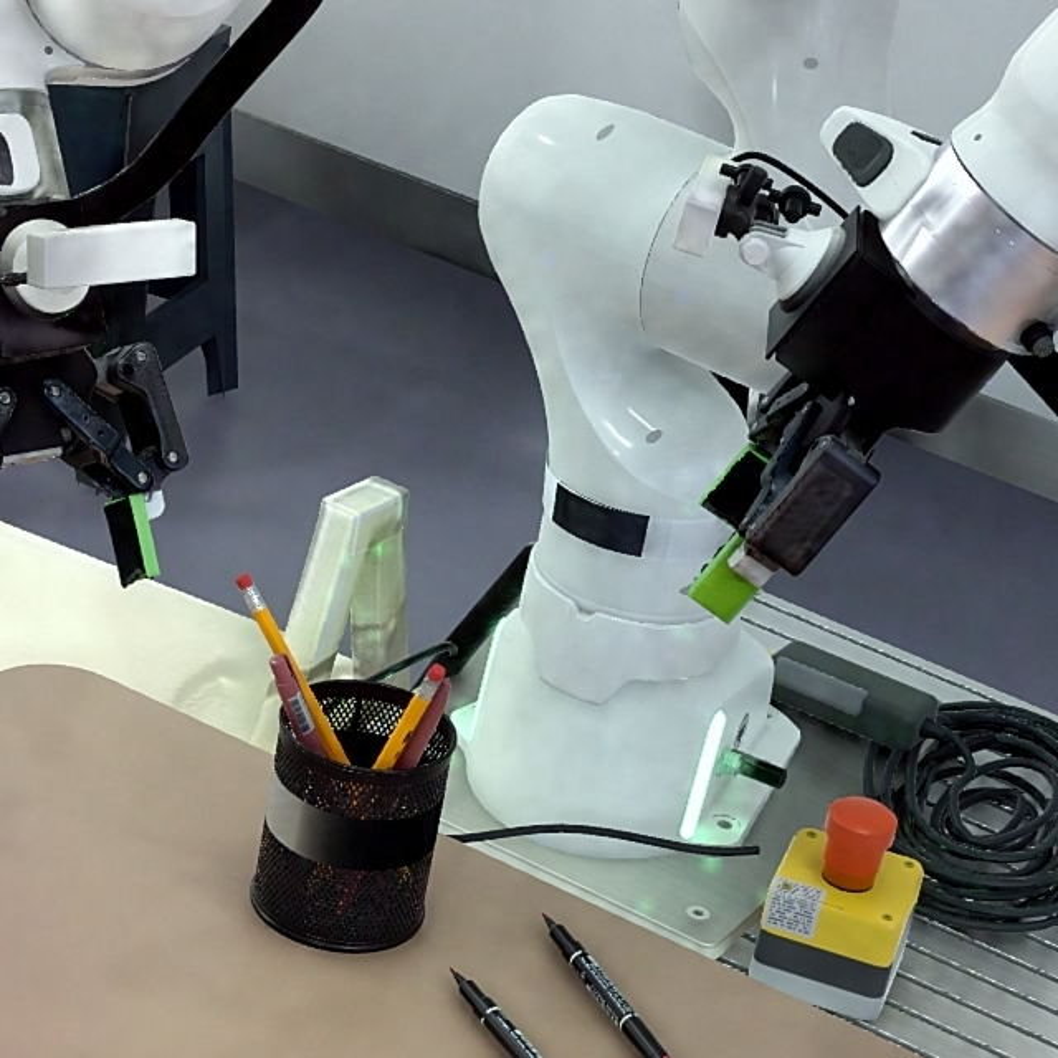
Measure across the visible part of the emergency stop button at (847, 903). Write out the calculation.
Real span ≈ 8.0 cm
Edges: (772, 879), (910, 923)
Apparent span = √((910 - 772)² + (923 - 879)²) = 145 px
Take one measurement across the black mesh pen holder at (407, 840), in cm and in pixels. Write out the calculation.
Real span ≈ 12.8 cm
Edges: (330, 951), (376, 681)
Apparent span = √((376 - 330)² + (951 - 681)²) = 274 px
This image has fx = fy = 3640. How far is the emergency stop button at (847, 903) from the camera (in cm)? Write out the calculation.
Depth = focal length × real span / apparent span = 3640 × 8.0 / 145 = 200.8 cm
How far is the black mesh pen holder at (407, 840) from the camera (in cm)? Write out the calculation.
Depth = focal length × real span / apparent span = 3640 × 12.8 / 274 = 170.0 cm
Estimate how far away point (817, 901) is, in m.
1.916
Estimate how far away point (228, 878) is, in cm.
170.8
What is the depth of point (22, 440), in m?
1.578
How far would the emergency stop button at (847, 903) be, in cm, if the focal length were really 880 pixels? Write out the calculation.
Depth = focal length × real span / apparent span = 880 × 8.0 / 145 = 48.6 cm
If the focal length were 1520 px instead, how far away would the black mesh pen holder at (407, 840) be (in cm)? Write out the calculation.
Depth = focal length × real span / apparent span = 1520 × 12.8 / 274 = 71.0 cm
